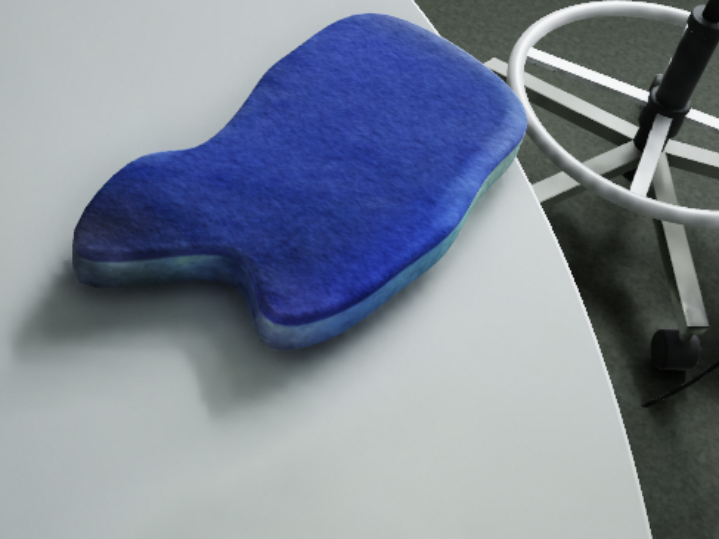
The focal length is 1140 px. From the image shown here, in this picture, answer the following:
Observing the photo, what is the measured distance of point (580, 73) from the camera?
1.741 m

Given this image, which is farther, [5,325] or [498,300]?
[498,300]

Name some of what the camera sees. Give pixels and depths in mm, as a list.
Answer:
- stool (672,102): 1695 mm
- blue sponge (341,179): 305 mm

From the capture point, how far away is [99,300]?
0.283 m

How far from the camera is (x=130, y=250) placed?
0.277 meters

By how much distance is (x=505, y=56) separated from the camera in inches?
83.71

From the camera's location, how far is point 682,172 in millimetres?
2000

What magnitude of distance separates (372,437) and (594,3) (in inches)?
66.67

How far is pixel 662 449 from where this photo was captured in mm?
1608

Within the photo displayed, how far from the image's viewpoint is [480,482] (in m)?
0.267

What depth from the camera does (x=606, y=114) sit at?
1.842 m

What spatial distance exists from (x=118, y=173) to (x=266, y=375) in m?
0.066

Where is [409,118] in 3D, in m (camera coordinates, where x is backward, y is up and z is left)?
(-0.327, 0.043, -0.014)

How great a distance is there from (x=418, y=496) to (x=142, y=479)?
6.3cm

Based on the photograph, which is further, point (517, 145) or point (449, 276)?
point (517, 145)

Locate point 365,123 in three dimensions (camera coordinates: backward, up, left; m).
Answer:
(-0.322, 0.041, -0.002)
